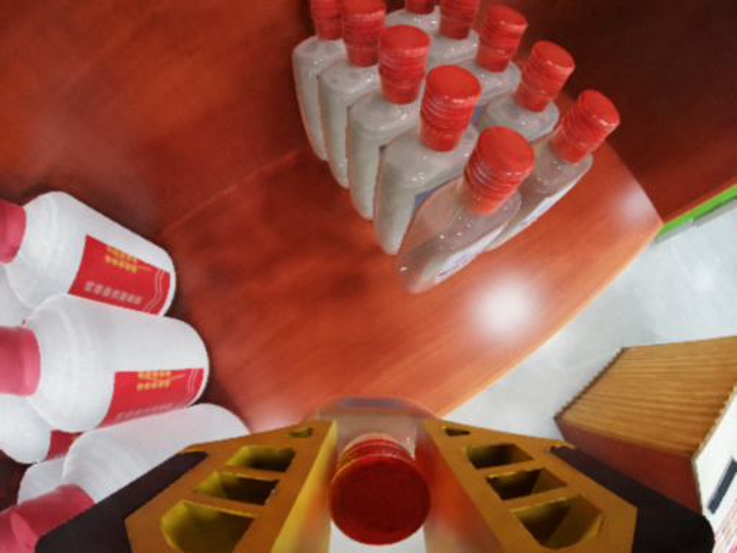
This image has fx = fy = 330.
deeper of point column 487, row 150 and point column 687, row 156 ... point column 687, row 156
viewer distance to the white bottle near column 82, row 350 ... 11 centimeters
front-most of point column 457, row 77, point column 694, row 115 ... point column 457, row 77
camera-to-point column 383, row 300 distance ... 25 centimeters
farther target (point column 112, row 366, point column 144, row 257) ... point column 144, row 257
